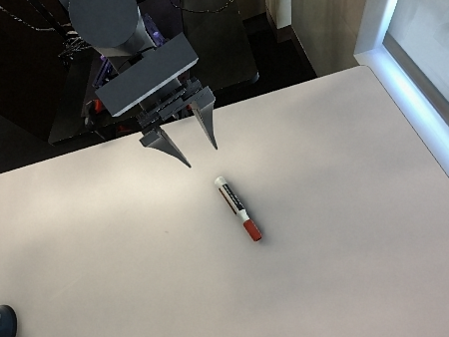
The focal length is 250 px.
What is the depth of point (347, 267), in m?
0.33
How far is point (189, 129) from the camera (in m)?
0.53
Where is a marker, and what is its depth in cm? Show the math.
Location: (238, 208)
Endpoints: (217, 178), (245, 220)
Apparent size = sqrt((245 - 217)^2 + (220 - 178)^2) = 50 px
Real size ≈ 8.4 cm
Distance = focal length * real size / apparent size = 250 * 8.4 / 50 = 42.0 cm
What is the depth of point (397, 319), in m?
0.29
